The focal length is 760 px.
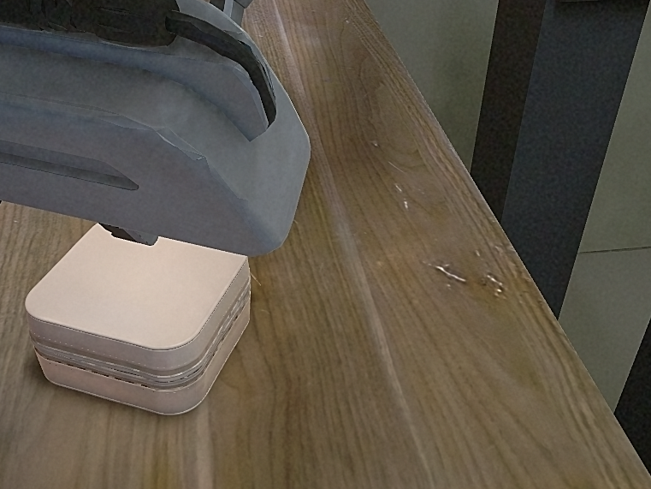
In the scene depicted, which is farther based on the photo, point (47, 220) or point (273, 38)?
point (273, 38)

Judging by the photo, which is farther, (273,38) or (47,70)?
(273,38)

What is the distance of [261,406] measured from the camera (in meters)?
0.408

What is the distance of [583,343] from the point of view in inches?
67.25

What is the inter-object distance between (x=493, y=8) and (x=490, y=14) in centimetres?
1.2

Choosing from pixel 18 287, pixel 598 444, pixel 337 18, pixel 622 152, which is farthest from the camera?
pixel 622 152

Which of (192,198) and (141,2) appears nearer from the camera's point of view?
(141,2)

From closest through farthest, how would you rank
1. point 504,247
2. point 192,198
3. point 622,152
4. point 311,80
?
point 192,198 < point 504,247 < point 311,80 < point 622,152

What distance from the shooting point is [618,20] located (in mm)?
978

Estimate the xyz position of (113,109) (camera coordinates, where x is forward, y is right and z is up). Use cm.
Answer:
(14.8, -4.1, 2.6)

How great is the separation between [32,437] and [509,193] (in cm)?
85.4

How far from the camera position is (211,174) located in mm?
161

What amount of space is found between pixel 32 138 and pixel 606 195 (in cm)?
186.3

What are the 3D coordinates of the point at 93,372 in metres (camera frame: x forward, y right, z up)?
(0.396, -0.121, -0.067)

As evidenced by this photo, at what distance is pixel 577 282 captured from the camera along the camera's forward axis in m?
1.881

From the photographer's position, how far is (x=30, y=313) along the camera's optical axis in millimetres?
389

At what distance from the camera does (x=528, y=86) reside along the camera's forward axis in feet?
3.323

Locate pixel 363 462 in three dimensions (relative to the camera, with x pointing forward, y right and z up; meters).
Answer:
(0.382, 0.019, -0.109)

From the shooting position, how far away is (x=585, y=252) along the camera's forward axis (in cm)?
198.0

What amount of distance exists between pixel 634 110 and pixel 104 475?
1641mm

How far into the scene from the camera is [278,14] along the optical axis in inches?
34.24

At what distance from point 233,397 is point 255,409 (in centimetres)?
1.5

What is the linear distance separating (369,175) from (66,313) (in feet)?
0.929
